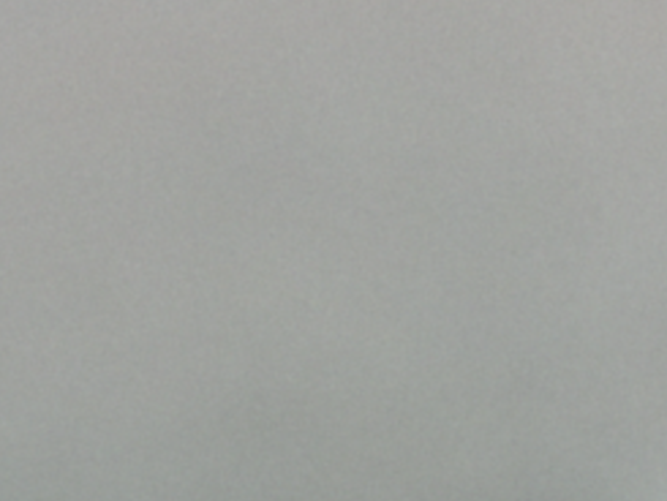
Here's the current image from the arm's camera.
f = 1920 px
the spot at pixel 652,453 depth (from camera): 5.4 inches.
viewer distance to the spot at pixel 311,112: 5.7 inches.
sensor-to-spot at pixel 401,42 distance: 5.8 inches.
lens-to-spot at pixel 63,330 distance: 5.5 inches.
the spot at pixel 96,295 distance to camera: 5.5 inches.
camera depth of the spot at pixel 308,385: 5.4 inches.
